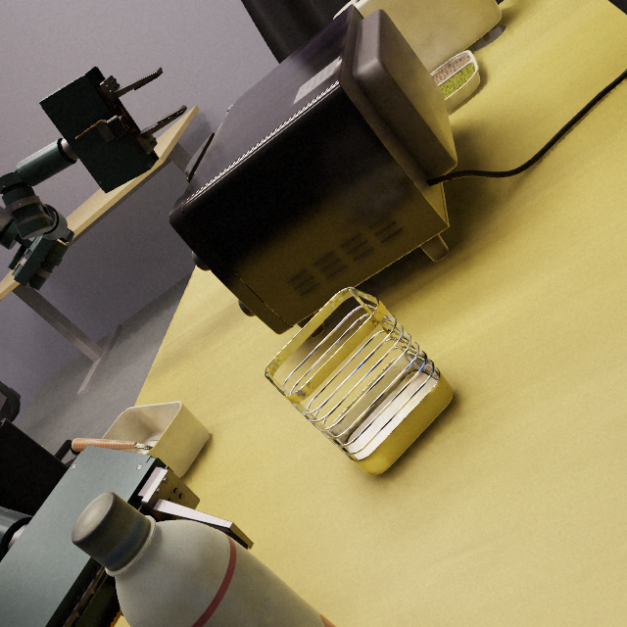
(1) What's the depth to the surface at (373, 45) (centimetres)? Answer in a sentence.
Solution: That's 74.7 centimetres.
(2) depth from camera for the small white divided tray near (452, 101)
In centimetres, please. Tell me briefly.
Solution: Approximately 102.6 centimetres.
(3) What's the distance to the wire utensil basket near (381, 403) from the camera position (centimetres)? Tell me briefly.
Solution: 61.4 centimetres.
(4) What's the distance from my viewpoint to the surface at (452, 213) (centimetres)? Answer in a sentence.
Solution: The surface at (452, 213) sits about 79.5 centimetres away.
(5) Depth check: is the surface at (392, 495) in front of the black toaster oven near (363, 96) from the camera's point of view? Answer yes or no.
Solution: yes
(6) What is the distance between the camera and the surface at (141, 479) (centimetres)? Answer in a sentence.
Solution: It's roughly 47.8 centimetres from the lens.
